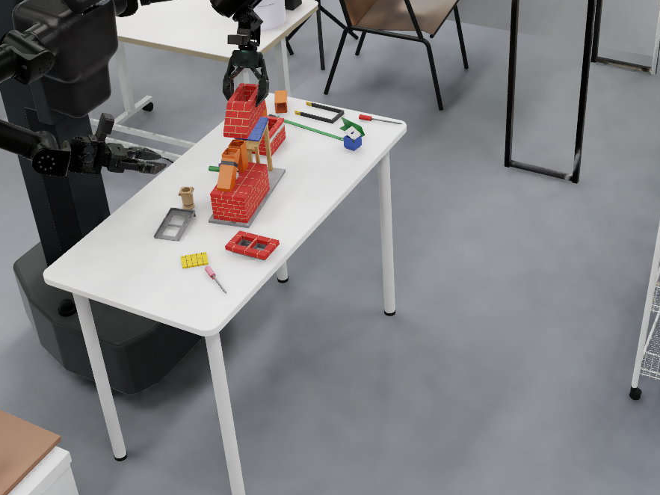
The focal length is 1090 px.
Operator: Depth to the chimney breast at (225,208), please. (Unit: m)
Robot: 3.22
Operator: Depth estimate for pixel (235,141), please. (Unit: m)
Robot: 3.28
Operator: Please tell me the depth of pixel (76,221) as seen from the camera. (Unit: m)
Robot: 3.68
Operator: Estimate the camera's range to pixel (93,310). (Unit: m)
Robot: 3.71
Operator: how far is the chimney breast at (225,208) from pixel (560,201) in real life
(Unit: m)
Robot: 1.91
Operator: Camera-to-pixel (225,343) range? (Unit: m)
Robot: 4.01
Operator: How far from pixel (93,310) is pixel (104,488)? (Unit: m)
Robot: 0.61
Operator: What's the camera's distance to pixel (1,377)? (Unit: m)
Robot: 3.93
